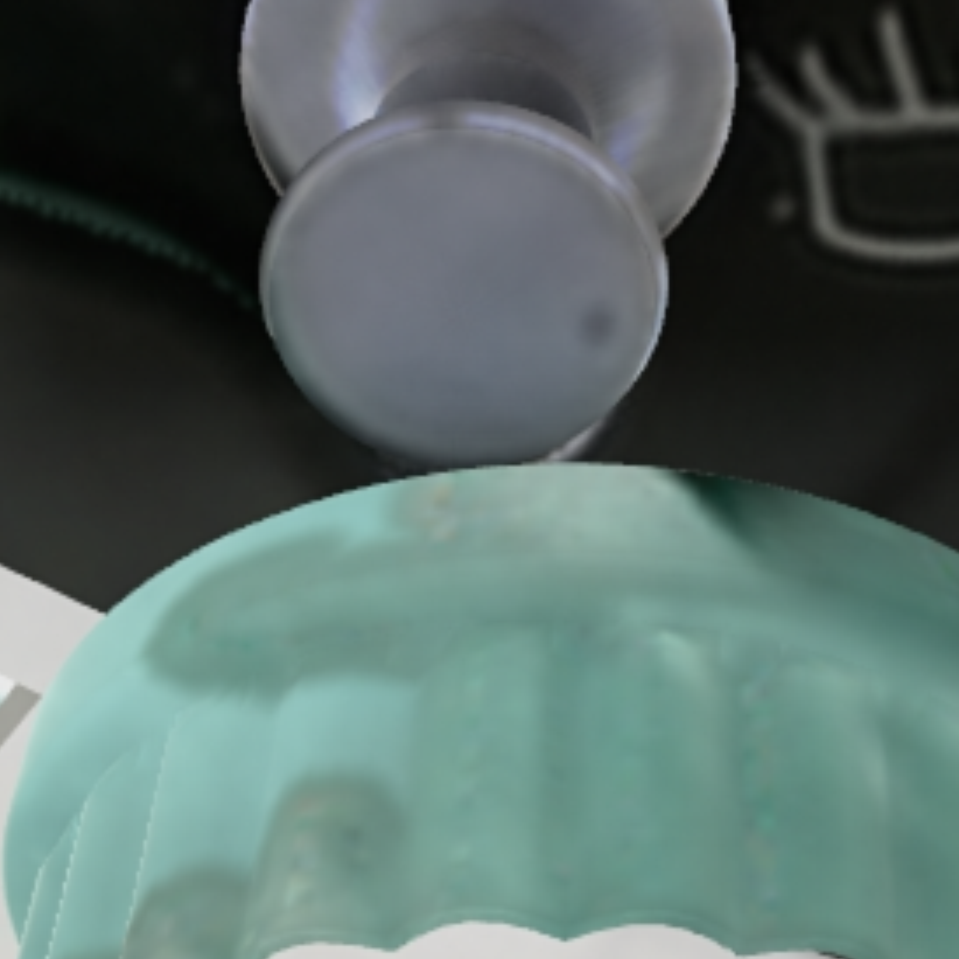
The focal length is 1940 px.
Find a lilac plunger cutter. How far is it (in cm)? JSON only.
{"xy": [474, 176], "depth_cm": 10.5}
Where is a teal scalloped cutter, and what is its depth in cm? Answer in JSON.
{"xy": [414, 785], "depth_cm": 8.7}
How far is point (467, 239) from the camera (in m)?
0.107
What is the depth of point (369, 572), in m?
0.092
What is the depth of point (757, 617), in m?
0.092
